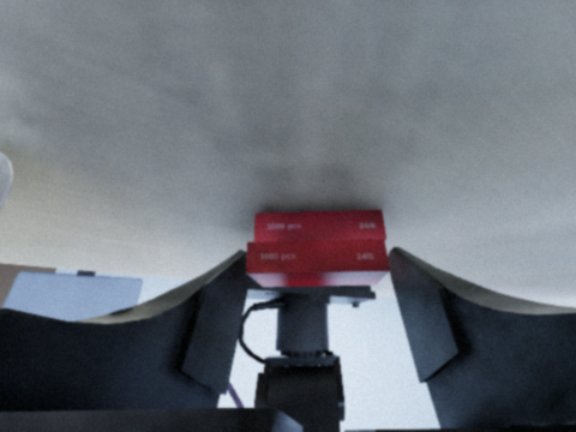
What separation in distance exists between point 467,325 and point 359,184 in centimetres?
6.6

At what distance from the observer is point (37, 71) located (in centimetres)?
7.3

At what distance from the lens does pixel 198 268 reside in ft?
0.862

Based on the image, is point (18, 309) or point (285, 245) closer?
point (285, 245)

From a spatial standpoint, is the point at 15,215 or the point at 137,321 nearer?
the point at 137,321

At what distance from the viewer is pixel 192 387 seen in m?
0.093

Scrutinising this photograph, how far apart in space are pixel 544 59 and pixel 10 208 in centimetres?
22.7

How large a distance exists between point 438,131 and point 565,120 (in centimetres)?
3.9

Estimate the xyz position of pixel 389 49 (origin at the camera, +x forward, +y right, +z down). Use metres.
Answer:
(0.059, 0.025, -0.040)

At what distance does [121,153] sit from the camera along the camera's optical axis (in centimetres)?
10.2

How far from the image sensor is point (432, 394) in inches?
3.98

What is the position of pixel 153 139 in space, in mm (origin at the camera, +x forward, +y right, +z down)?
(94, -45, -26)

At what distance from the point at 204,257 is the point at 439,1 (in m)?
0.218

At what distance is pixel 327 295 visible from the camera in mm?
305

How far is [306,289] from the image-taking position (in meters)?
0.293

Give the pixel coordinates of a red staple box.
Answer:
[281,261]

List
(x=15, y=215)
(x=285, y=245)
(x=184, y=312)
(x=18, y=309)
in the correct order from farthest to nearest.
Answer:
(x=18, y=309) → (x=15, y=215) → (x=285, y=245) → (x=184, y=312)

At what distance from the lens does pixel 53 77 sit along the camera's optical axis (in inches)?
2.91
